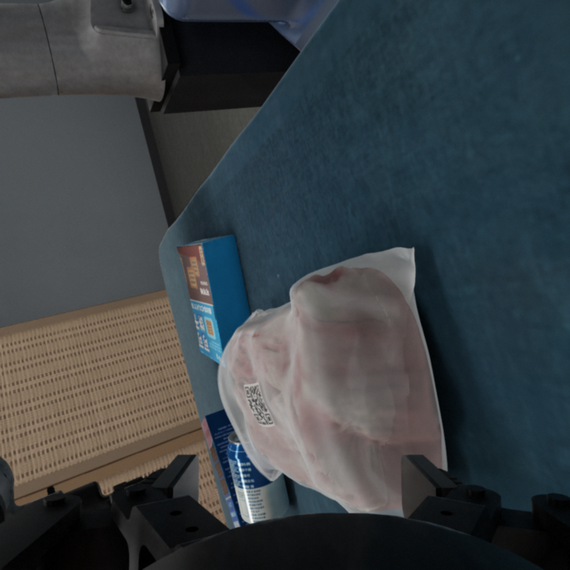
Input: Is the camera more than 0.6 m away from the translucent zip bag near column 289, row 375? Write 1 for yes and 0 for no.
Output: 0
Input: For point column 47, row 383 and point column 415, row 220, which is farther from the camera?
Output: Point column 47, row 383
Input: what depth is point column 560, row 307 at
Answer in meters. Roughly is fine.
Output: 0.20 m
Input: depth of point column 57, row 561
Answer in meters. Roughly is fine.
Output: 0.11 m
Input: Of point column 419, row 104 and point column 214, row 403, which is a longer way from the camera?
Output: Point column 214, row 403
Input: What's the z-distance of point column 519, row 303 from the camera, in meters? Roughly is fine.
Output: 0.22 m
